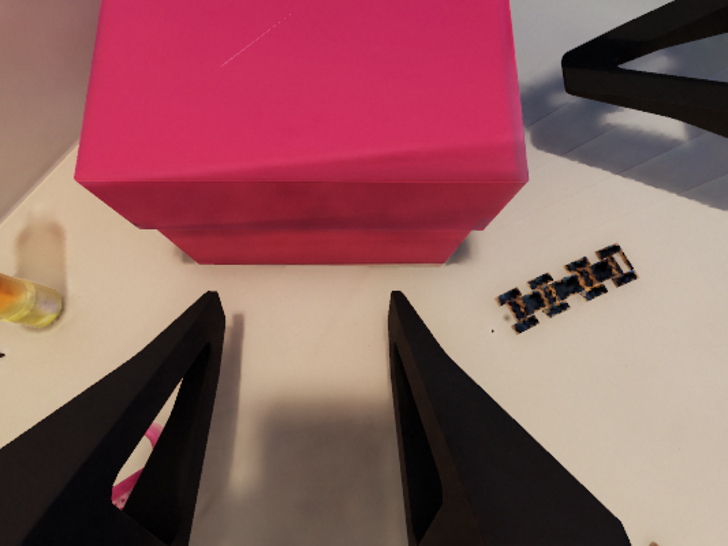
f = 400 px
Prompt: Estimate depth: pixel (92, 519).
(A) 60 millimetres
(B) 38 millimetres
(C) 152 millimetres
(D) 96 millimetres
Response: A

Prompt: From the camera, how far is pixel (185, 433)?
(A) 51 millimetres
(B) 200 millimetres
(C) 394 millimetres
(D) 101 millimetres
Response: D

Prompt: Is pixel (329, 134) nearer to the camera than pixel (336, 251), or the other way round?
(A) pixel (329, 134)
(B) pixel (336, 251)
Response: A

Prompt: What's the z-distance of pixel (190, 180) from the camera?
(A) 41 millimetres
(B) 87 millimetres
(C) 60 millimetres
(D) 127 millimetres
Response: B

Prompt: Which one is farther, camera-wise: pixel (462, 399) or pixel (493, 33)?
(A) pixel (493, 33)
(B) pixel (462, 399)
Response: A

